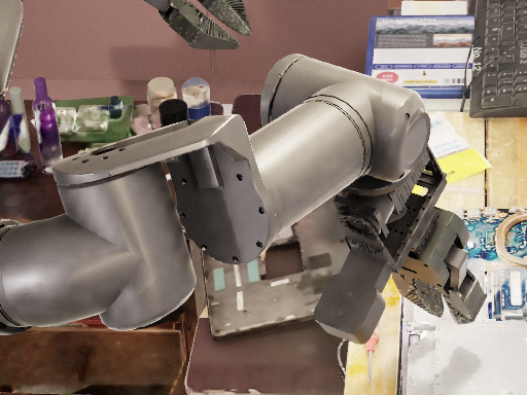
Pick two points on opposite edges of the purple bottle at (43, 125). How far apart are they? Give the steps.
True span ≈ 3.6 cm
Endpoints: (35, 127), (57, 124)
Span in the image = √((57 - 35)² + (127 - 124)²) = 22 px
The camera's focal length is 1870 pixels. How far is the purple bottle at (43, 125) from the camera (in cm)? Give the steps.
Depth = focal length · true span / span in the image = 1870 · 3.6 / 22 = 306.0 cm
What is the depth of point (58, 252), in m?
1.312
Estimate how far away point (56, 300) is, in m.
1.316
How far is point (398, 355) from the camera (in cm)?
183.2
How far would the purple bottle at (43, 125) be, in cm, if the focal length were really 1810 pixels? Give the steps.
Depth = focal length · true span / span in the image = 1810 · 3.6 / 22 = 296.2 cm
